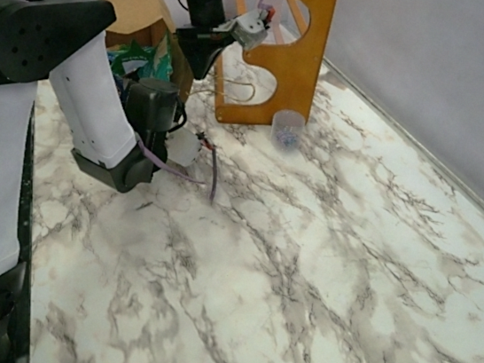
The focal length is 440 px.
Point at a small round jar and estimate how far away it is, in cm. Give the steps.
Position in the image: (278, 138)
Endpoints: (270, 135), (300, 140)
Size in pixels = sqrt((300 - 270)**2 + (140 - 135)**2) = 30 px
Physical size ~ 5.7 cm
Depth = focal length * physical size / size in pixels = 440 * 5.7 / 30 = 83.6 cm
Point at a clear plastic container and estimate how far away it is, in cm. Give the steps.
Position in the image: (282, 115)
Endpoints: (273, 121), (304, 121)
Size in pixels = 304 - 273 = 31 px
Physical size ~ 5.9 cm
Depth = focal length * physical size / size in pixels = 440 * 5.9 / 31 = 83.7 cm
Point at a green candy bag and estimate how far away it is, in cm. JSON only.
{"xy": [130, 59], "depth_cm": 88.0}
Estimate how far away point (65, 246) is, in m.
0.632
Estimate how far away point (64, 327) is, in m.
0.536
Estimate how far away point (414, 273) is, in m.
0.631
